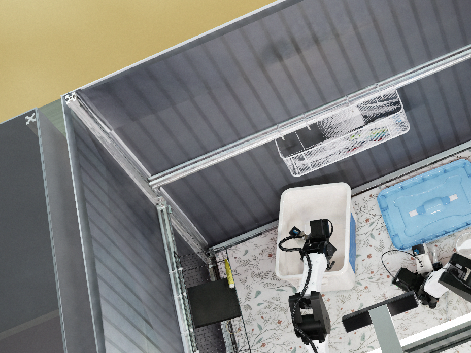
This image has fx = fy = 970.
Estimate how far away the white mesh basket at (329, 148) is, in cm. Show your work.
Actual span ≈ 14.4 cm
Edges: (333, 112), (351, 155)
Span in the image = √((351 − 333)² + (155 − 112)²) = 47 px
Distance from the camera = focal length × actual span ÷ span in the image = 970 × 14.4 ÷ 47 = 297.2 cm
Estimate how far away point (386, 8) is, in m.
2.693
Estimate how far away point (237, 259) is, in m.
3.324
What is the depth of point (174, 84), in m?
2.733
